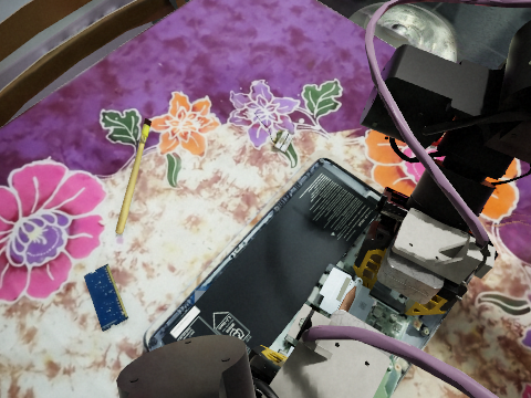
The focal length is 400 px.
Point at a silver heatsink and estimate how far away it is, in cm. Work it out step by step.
Position in the image: (360, 304)
Edges: (323, 287), (371, 306)
Size in pixels = √((371 - 323)² + (306 - 287)²) = 52 px
Real size ≈ 4.8 cm
Depth = focal length · real size / size in pixels = 400 · 4.8 / 52 = 36.9 cm
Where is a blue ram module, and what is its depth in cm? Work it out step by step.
Position in the image: (107, 313)
Edges: (95, 270), (115, 324)
Size in pixels = √((115 - 95)² + (324 - 270)²) = 58 px
Real size ≈ 6.8 cm
Depth = focal length · real size / size in pixels = 400 · 6.8 / 58 = 46.9 cm
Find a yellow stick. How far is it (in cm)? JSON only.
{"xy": [121, 230], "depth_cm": 47.0}
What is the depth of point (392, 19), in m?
1.320
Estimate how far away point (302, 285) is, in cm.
41.4
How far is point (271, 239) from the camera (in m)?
0.437
